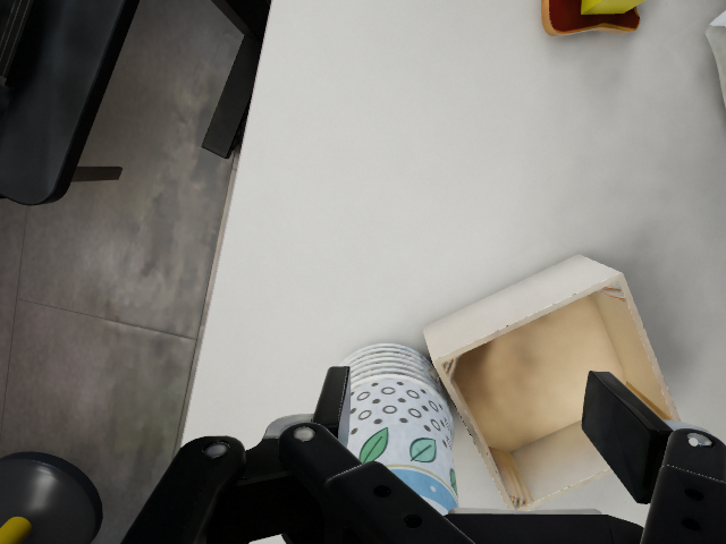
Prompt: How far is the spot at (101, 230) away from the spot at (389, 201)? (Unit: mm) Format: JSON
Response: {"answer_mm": 1103}

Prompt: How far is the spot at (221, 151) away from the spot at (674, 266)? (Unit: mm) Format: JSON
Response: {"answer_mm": 949}

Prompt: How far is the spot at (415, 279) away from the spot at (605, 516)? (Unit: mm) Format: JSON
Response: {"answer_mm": 271}

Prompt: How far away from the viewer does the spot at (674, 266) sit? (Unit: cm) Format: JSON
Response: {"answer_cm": 35.0}

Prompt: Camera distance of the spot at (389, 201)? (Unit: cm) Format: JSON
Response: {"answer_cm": 34.2}

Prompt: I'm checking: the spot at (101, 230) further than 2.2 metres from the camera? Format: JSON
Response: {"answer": false}

